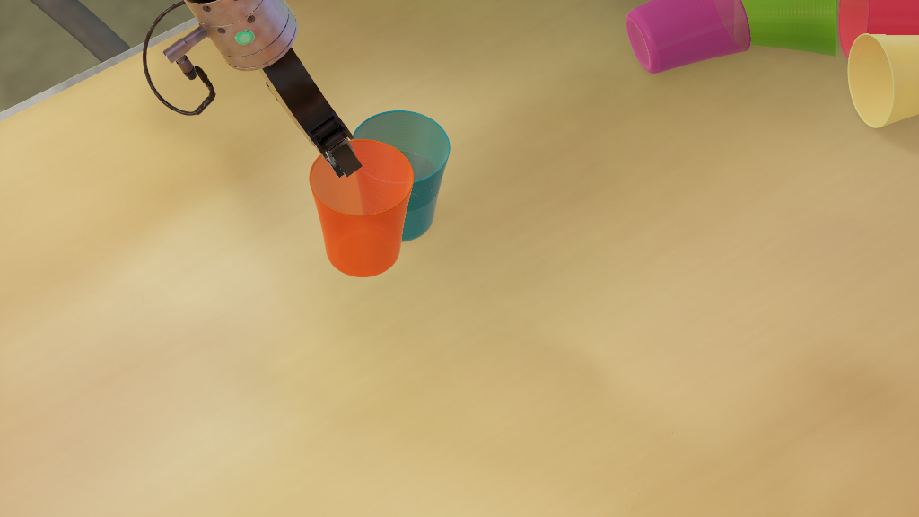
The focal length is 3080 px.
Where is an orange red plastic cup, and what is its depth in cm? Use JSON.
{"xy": [359, 242], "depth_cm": 218.7}
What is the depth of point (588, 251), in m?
2.329
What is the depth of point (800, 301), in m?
2.304
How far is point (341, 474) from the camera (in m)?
2.186
